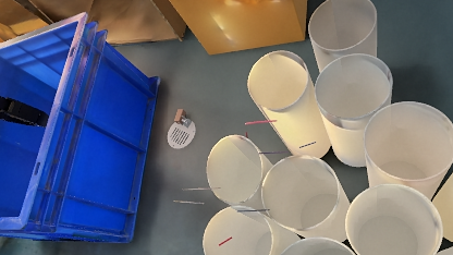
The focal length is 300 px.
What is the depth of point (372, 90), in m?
0.418
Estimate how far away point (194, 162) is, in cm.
62.6
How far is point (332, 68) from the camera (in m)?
0.378
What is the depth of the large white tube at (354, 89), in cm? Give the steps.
Physical size ≈ 13.8 cm
Edge pixels: (332, 146), (368, 54)
Size in the image = √((368 − 332)² + (146 − 54)²) = 99 px
Depth = focal length × physical size / size in the image = 300 × 13.8 / 99 = 41.8 cm
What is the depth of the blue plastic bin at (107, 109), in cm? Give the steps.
Physical size ≈ 40.7 cm
Edge pixels: (23, 238), (61, 20)
Size in the image = √((61 − 23)² + (238 − 20)²) = 221 px
Depth = focal length × physical size / size in the image = 300 × 40.7 / 221 = 55.2 cm
